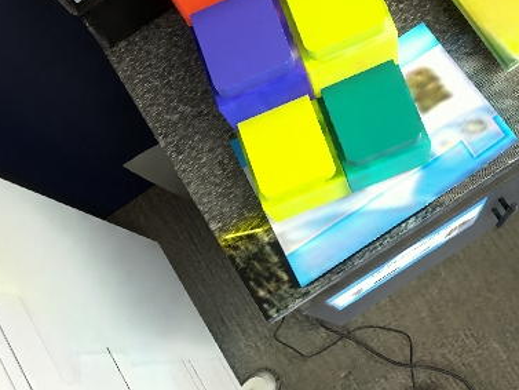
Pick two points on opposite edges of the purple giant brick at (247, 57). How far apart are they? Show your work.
Physical size: about 9.5 cm
Edges: (206, 73), (293, 40)
Apparent size = sqrt((293 - 206)^2 + (73 - 40)^2) = 93 px
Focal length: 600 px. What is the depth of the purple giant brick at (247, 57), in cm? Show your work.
Distance from the camera = focal length * physical size / apparent size = 600 * 9.5 / 93 = 61.3 cm
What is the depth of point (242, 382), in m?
1.574
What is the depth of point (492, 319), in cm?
149.8
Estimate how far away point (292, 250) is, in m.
0.716
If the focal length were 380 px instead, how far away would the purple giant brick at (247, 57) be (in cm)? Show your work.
Distance from the camera = focal length * physical size / apparent size = 380 * 9.5 / 93 = 38.8 cm
